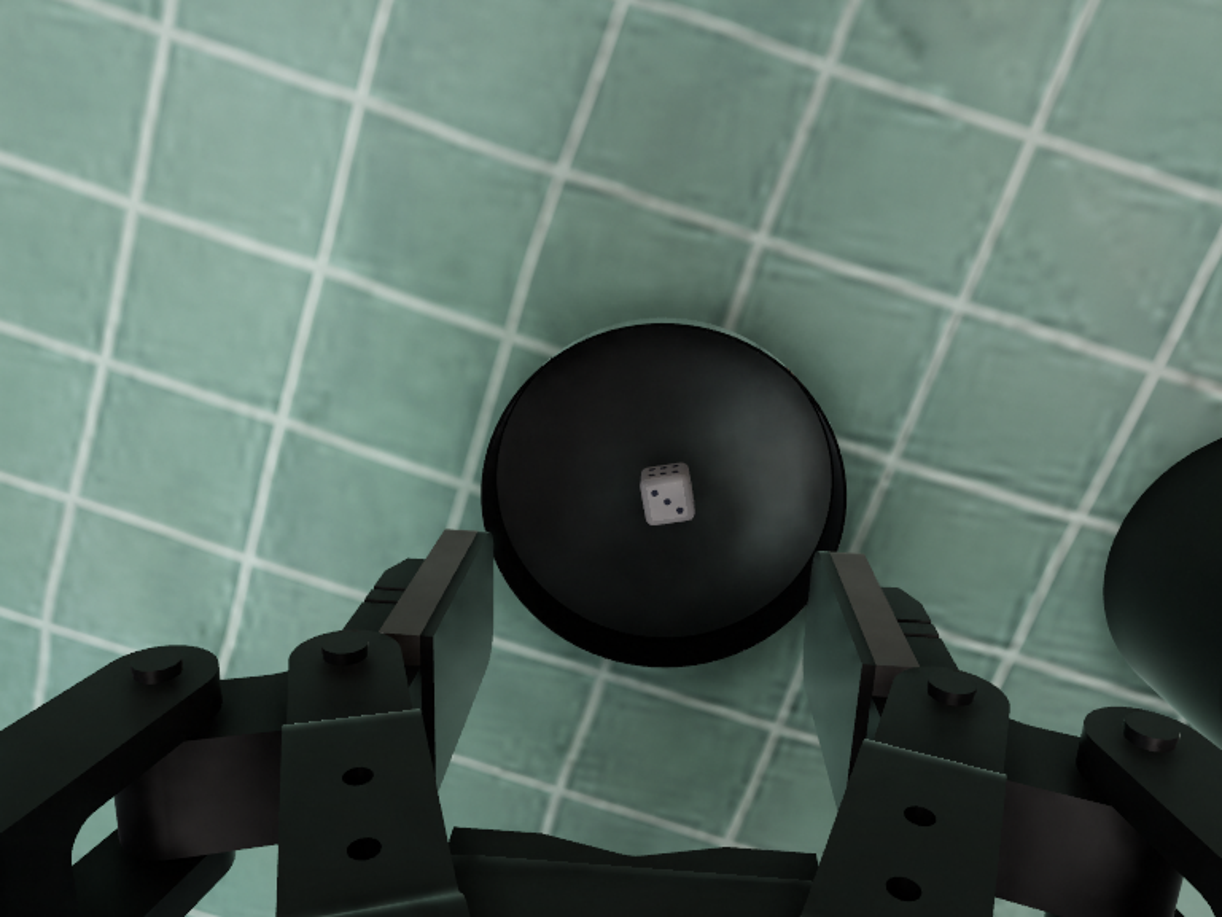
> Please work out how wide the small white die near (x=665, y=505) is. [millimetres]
12 mm
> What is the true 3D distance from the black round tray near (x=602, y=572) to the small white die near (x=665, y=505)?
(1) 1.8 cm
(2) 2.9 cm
2
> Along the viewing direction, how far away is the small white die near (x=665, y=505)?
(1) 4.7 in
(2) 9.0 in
2
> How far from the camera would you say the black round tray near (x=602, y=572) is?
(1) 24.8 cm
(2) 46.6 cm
1
